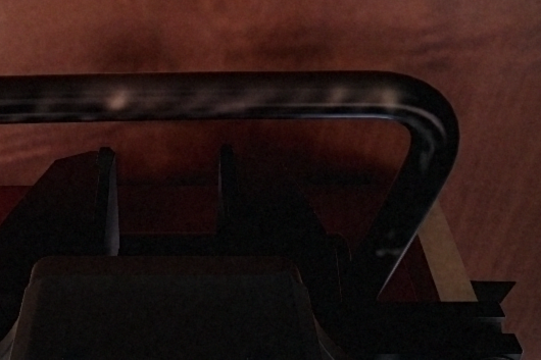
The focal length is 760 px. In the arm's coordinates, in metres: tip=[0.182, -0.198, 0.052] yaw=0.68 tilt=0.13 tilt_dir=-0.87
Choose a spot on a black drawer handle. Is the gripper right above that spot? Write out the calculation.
Black drawer handle: at (366, 225)
Where the gripper would land: (167, 85)
Gap right in the image ≈ 0.047 m
Gap up in the image ≈ -0.031 m
Image right, in the arm's axes = (cos(yaw), sin(yaw)) = (cos(0.68), sin(0.68)) = (0.778, 0.629)
Image up, in the arm's axes = (-sin(yaw), cos(yaw)) = (-0.629, 0.778)
Move = gap right · image right + gap up · image up = 0.047 · (0.778, 0.629) + (-0.031) · (-0.629, 0.778) = (0.056, 0.005) m
Target = tip + move = (0.182, -0.198) + (0.056, 0.005) = (0.238, -0.193) m
Length of the move = √(0.056² + 0.005²) = 0.056 m
Lined up (within 0.02 m)? 0.056 ≥ 0.02, so no
